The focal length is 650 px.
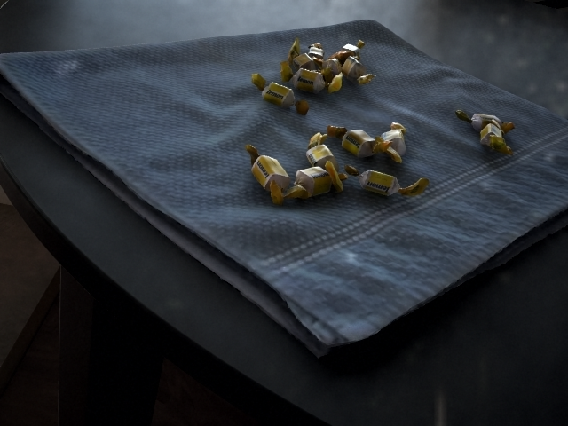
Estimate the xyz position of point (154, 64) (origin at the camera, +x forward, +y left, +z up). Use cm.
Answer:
(51.1, 10.2, 11.7)

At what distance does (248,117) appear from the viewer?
44.8 centimetres

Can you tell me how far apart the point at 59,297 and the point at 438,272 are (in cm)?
116.1

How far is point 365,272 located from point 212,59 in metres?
0.293

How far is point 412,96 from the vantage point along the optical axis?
0.567m

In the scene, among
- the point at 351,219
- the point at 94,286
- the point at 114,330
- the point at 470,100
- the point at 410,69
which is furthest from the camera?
the point at 410,69

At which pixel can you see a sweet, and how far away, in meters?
[358,73], 0.551 meters

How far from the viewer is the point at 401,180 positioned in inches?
16.60

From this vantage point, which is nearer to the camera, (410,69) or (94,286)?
(94,286)

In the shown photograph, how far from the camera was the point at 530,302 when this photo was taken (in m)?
0.345

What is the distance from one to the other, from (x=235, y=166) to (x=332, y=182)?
5.9cm

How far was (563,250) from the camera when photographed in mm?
400

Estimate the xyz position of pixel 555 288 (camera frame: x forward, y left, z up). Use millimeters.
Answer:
(361, -151, -42)

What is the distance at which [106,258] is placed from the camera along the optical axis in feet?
1.008

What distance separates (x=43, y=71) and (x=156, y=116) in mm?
88

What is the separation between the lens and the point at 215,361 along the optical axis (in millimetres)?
266

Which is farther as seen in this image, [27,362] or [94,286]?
[27,362]

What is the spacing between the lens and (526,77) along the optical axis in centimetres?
71.3
